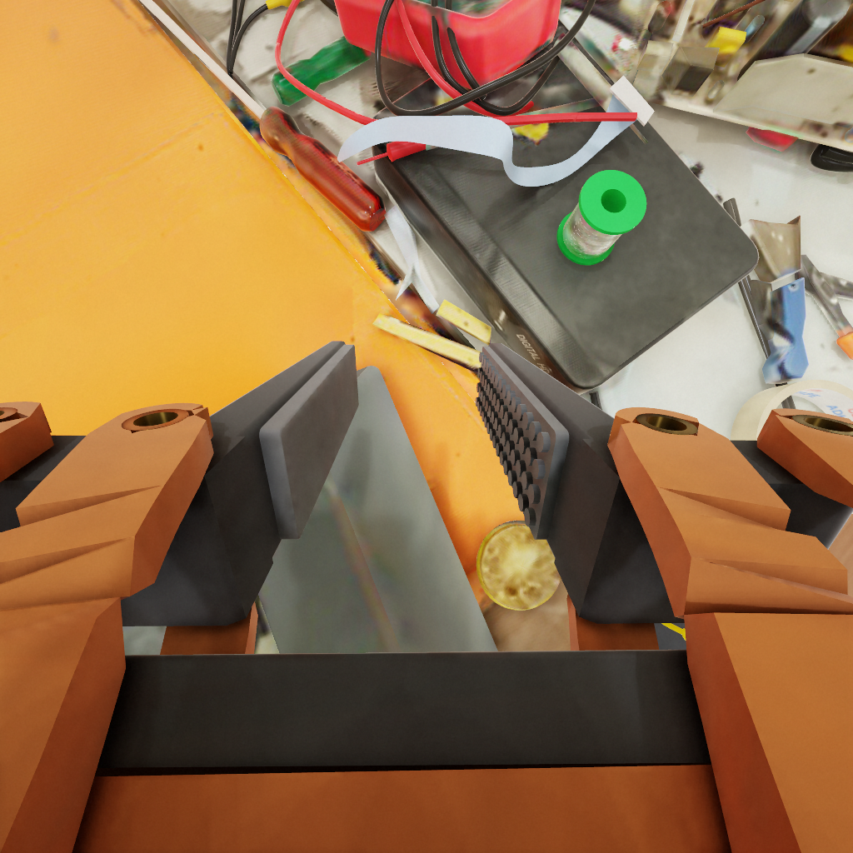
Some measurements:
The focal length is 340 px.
fingertip move to the red multimeter near column 445, row 33: 16 millimeters to the right, 147 millimeters up and 149 millimeters forward
jaw tips to the long yellow strip near column 464, row 359 forward along the tool axis: 119 millimeters
offset from gripper axis to the green solder wire spool: 90 millimeters to the right and 58 millimeters up
gripper advance to level with the green solder wire spool: 93 millimeters
pre-approach end effector alignment for the red handled screwdriver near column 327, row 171: 58 millimeters to the left and 90 millimeters up
Wrist camera up/down from the gripper's centerline toward the pale blue flat ribbon near column 416, row 128: Up
the red handled screwdriver ahead of fingertips along the tool axis: 166 millimeters
move to the spot at pixel column 380, row 138 in tool frame: 19 millimeters to the left, 94 millimeters up and 121 millimeters forward
